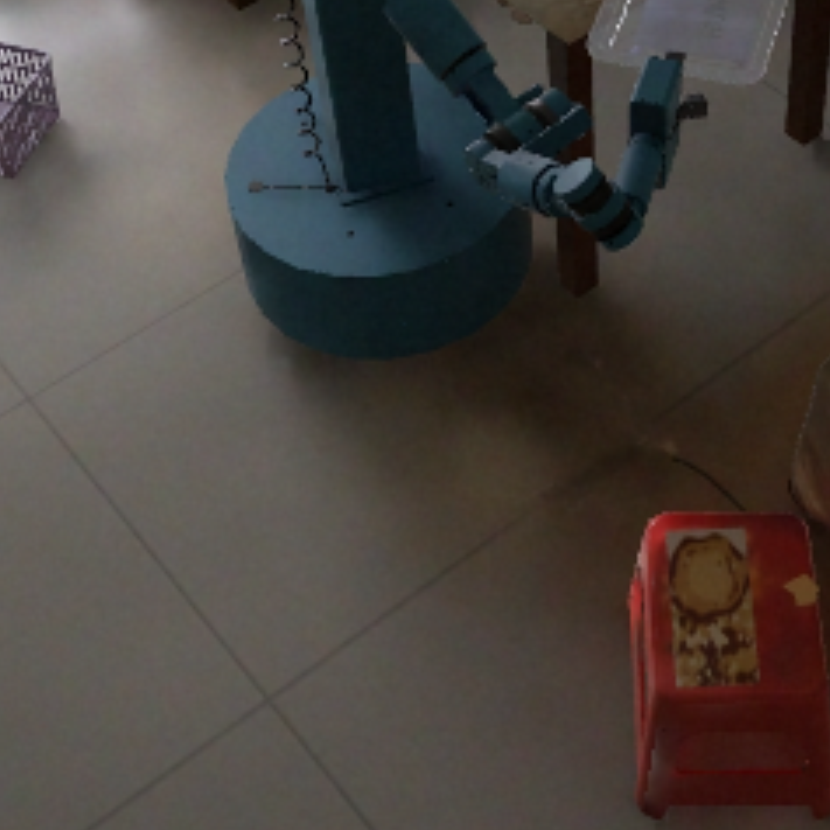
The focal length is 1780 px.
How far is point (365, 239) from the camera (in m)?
3.129
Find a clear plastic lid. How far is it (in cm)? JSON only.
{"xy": [723, 19], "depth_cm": 232.1}
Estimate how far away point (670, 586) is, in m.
2.587
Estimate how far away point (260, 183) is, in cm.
324.8
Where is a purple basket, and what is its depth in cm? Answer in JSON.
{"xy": [22, 127], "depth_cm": 370.8}
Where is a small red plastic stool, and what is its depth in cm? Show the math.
Position in the image: (730, 590)
Edges: (725, 512), (736, 805)
Apparent size = sqrt((736 - 725)**2 + (805 - 512)**2) = 293 px
Physical size ~ 41.7 cm
Depth = focal length * physical size / apparent size = 1780 * 41.7 / 293 = 253.3 cm
